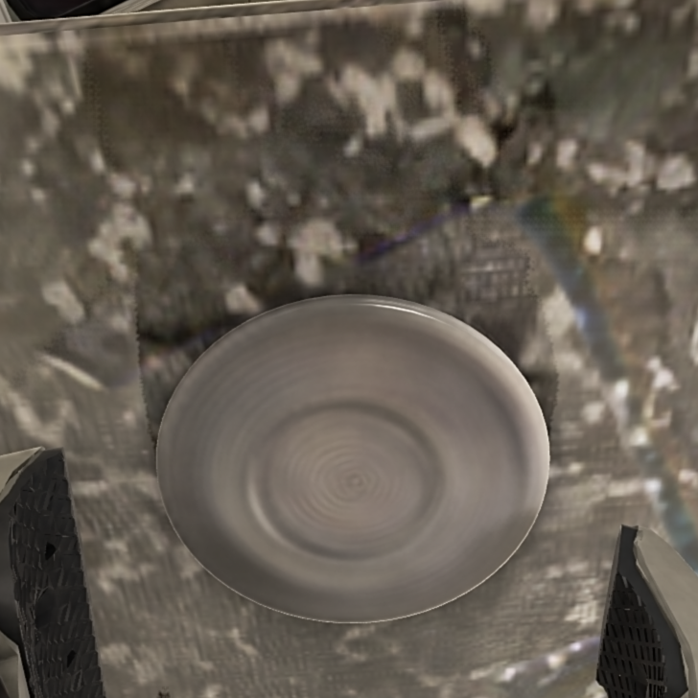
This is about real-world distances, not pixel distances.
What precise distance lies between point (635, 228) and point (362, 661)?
0.111m

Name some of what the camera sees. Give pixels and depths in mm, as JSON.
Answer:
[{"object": "small burner cap", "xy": [381, 472], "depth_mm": 131}]

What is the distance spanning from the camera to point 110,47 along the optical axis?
101mm

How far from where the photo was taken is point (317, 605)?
0.475ft

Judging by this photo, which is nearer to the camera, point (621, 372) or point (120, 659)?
point (621, 372)

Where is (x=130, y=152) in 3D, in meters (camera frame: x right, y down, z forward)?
(-0.035, -0.031, 0.108)

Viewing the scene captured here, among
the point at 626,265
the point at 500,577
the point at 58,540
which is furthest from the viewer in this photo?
the point at 500,577

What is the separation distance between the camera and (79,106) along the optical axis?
10.5 cm

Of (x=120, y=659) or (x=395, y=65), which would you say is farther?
(x=120, y=659)

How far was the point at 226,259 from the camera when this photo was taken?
0.380 feet

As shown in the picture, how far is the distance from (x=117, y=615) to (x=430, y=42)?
0.432 ft

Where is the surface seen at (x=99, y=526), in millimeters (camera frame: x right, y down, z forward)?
(-51, 37, 141)

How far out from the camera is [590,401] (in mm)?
128

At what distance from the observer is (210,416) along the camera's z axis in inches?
4.89

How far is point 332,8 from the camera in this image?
99 millimetres

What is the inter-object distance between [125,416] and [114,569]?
0.126 ft

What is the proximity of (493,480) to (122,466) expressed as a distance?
0.072 m

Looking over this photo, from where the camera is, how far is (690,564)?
0.478 ft
